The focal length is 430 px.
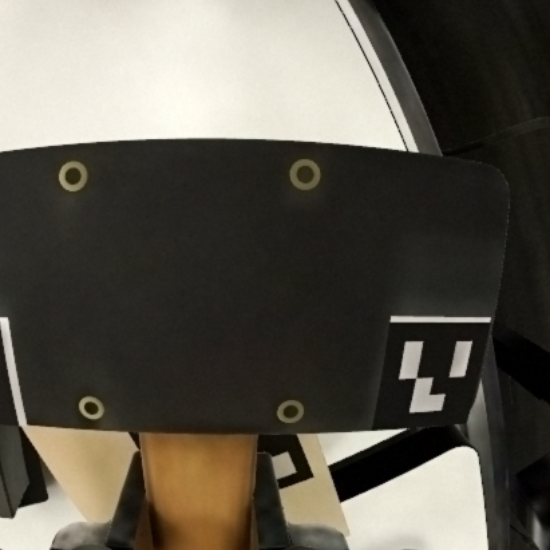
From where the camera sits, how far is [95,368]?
60 mm

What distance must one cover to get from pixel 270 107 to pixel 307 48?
0.108ft

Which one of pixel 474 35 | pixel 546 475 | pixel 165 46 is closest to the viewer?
pixel 165 46

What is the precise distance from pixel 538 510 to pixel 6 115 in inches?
27.20

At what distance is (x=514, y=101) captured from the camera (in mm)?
955

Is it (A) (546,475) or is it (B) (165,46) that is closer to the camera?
(B) (165,46)

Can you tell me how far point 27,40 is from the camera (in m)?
0.154

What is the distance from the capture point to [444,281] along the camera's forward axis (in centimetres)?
6.4

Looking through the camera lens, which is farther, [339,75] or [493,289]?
[339,75]

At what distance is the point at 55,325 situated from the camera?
5.8cm

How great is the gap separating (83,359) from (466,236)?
6.2 centimetres

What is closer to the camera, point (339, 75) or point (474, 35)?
point (339, 75)

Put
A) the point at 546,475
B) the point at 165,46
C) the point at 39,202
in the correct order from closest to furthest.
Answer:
the point at 39,202
the point at 165,46
the point at 546,475

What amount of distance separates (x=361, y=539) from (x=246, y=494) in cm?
19.1

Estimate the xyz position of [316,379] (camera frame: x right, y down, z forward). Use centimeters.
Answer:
(0.7, 1.6, 6.5)

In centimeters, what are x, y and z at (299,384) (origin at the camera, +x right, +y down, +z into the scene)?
(0.4, 1.7, 6.5)

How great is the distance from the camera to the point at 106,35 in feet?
0.525

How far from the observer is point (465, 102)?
0.940 meters

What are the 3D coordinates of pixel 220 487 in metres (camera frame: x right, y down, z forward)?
(-0.010, 0.042, 0.078)

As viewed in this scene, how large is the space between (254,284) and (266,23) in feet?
0.514

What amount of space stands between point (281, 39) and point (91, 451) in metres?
0.186

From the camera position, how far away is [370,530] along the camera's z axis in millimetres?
224

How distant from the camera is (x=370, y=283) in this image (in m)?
0.063
